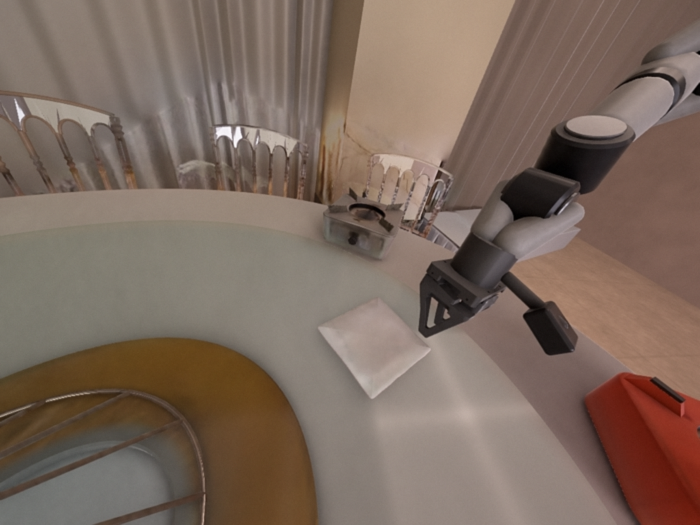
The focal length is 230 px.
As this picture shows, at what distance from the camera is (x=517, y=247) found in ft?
0.738

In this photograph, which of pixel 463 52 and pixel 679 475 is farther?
pixel 463 52

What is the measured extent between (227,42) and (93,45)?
629 millimetres

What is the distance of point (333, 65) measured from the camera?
54.64 inches

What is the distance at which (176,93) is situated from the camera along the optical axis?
4.196 ft

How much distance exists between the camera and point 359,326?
338 mm

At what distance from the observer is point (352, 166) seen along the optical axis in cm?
144.3

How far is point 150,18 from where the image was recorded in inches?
44.02

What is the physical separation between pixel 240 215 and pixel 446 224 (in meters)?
1.862

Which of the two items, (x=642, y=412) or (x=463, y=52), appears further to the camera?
(x=463, y=52)

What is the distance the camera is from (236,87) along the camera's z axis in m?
1.362

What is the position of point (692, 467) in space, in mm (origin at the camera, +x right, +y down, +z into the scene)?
(341, 205, 225)

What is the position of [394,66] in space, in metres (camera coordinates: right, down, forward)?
(0.232, -1.030, 1.184)

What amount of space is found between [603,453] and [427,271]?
329 millimetres

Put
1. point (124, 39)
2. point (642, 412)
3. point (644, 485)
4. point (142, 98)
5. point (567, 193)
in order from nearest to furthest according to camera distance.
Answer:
point (567, 193) → point (644, 485) → point (642, 412) → point (124, 39) → point (142, 98)

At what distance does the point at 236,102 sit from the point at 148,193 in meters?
1.175

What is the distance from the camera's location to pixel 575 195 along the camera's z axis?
215mm
